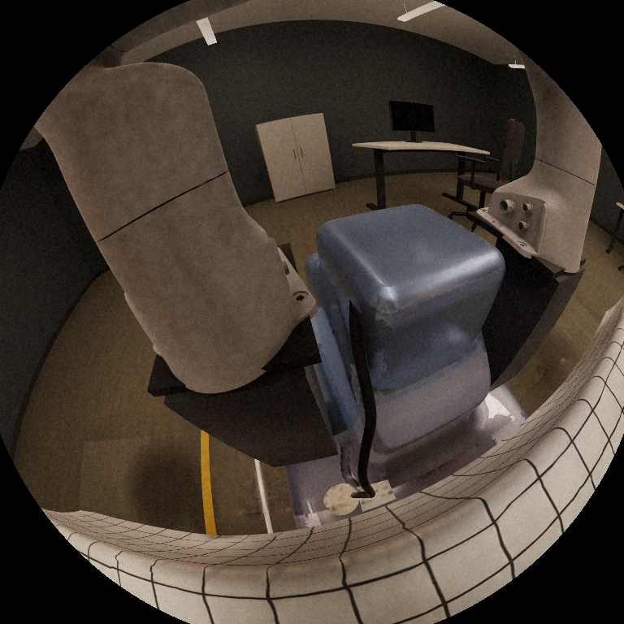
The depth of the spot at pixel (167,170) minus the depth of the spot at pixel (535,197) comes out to -10.1 centimeters.
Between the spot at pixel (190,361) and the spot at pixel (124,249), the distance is 9.2 centimeters.
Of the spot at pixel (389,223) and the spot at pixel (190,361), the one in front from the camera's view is the spot at pixel (190,361).
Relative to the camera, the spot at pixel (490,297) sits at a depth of 22.8 centimeters.
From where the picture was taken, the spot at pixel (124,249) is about 9.5 centimeters away.
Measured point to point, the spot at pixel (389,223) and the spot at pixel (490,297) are 16.4 centimeters apart.
